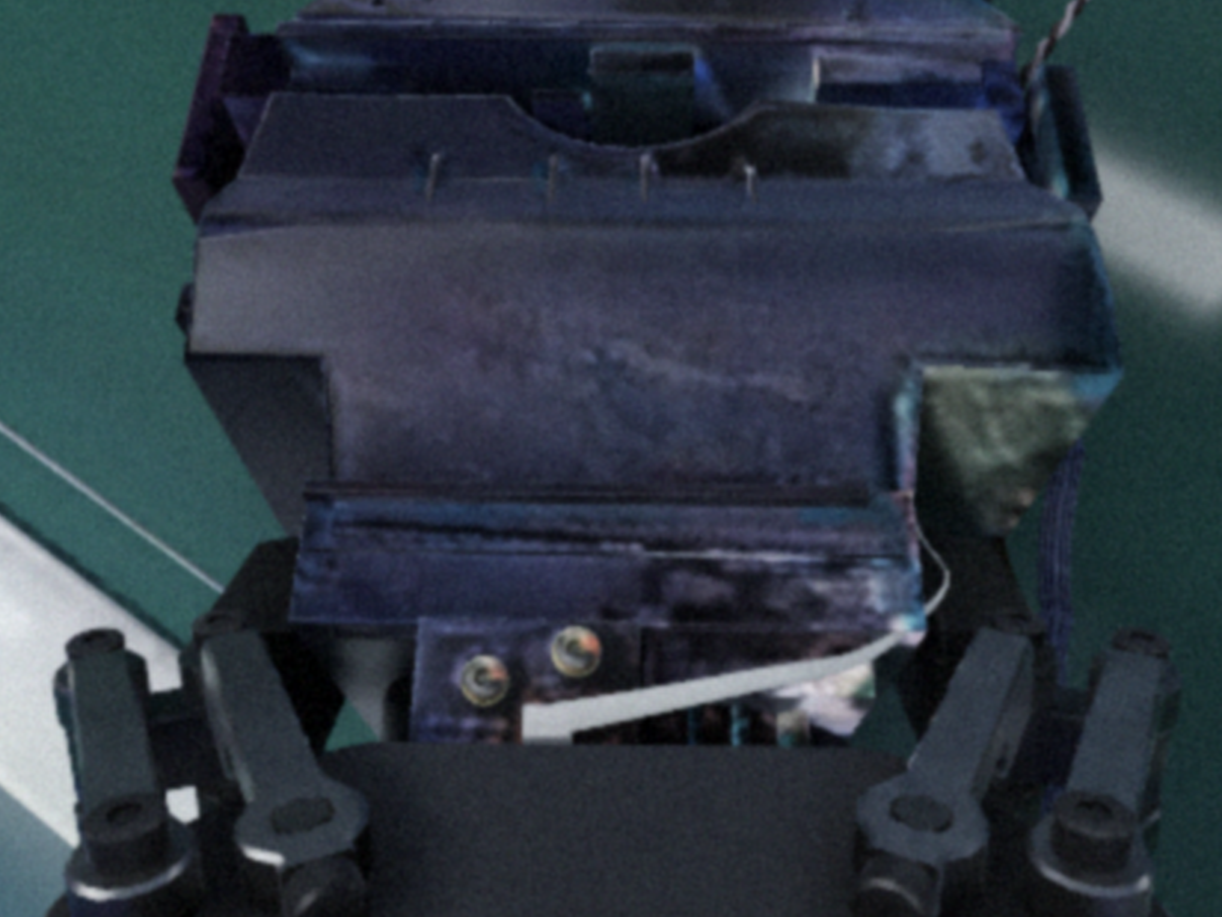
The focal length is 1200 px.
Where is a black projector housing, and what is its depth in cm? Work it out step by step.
Location: (654, 283)
Edge pixels: (193, 253), (1097, 212)
Size in the image = sqrt((1097 - 193)^2 + (253 - 212)^2) = 905 px
Real size ≈ 12.6 cm
Depth = focal length * real size / size in the image = 1200 * 12.6 / 905 = 16.7 cm
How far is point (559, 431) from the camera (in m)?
0.165
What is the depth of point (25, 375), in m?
0.313
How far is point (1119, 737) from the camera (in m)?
0.111
